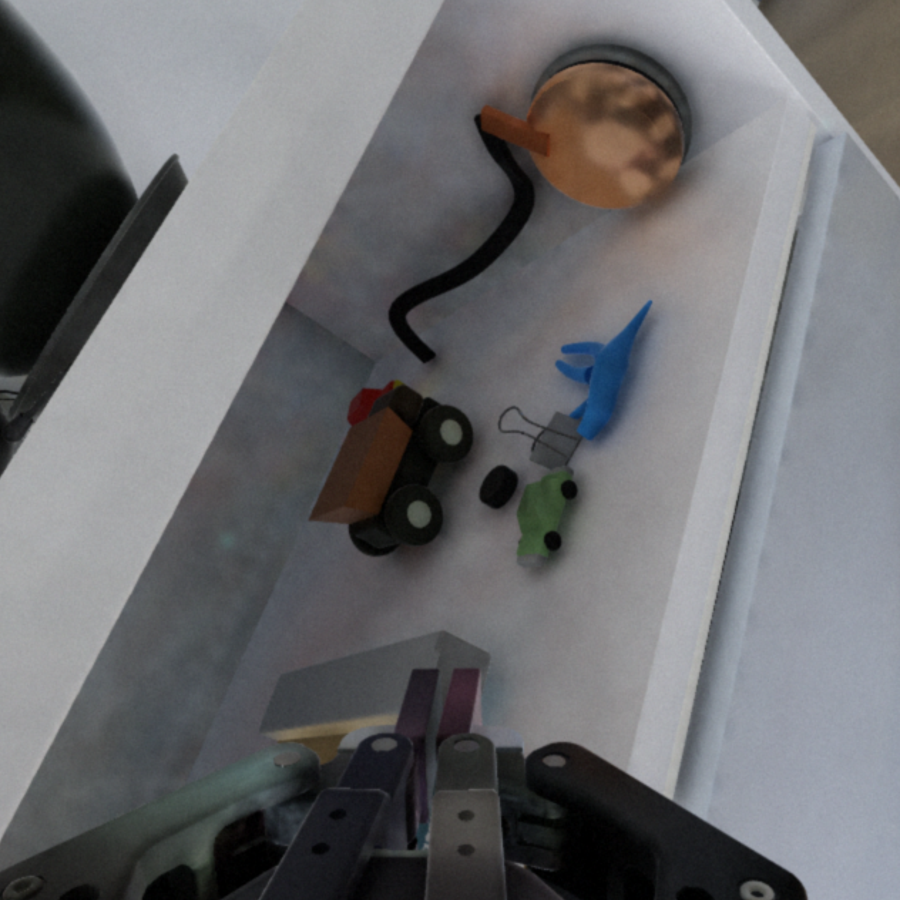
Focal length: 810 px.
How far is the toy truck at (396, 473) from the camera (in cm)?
48.4
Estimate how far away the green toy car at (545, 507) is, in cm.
38.2
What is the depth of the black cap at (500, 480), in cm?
42.3
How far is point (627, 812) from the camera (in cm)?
14.1
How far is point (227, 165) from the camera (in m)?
0.211
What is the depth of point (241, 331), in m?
0.206
